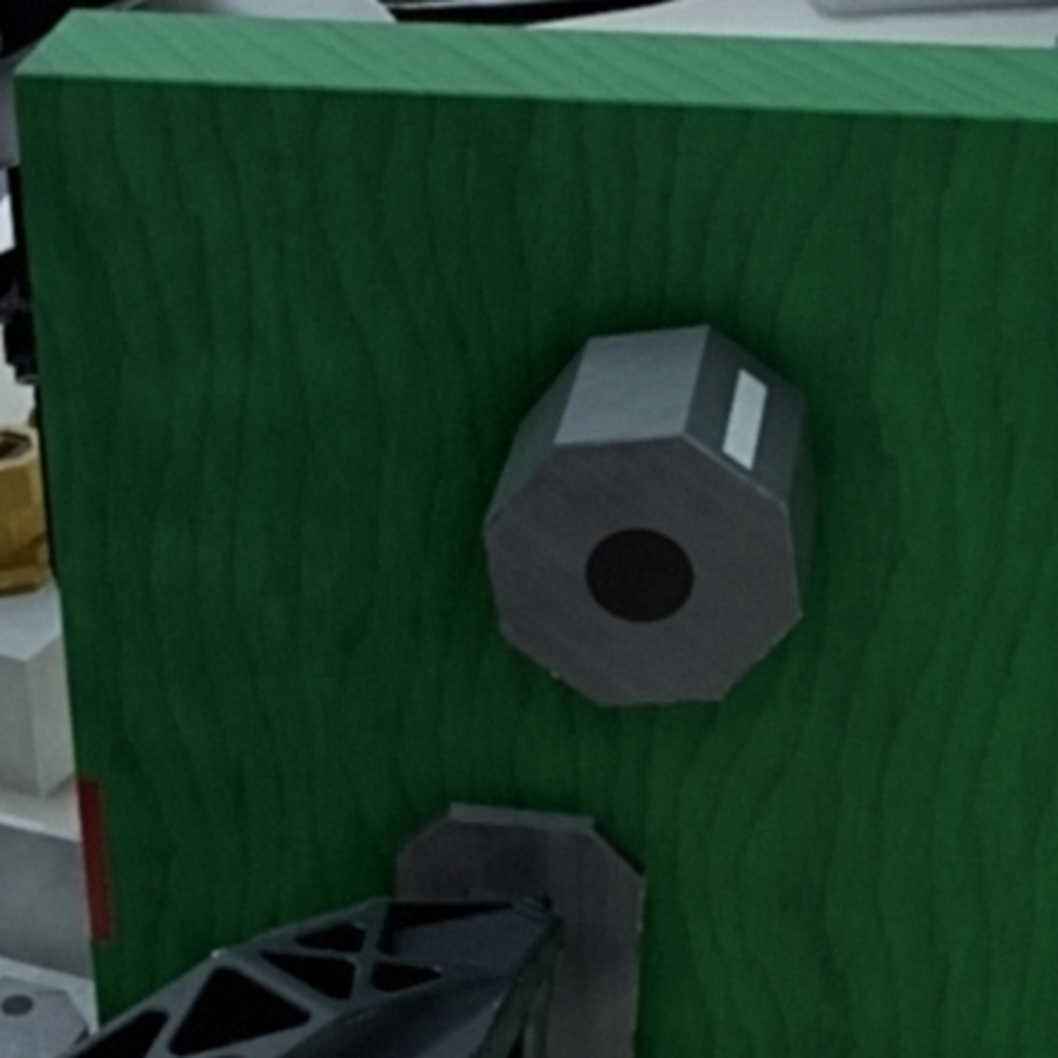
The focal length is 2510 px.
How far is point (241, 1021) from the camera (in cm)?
24.0
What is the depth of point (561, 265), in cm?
24.3
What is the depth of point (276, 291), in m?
0.253
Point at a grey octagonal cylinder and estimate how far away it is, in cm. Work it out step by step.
Position in the image: (604, 488)
Opposite edges: (629, 334), (670, 701)
Size in the image = √((670 − 629)² + (701 − 334)²) = 369 px
True size ≈ 3.6 cm
Distance from the camera = focal length × true size ÷ size in the image = 2510 × 3.6 ÷ 369 = 24.5 cm
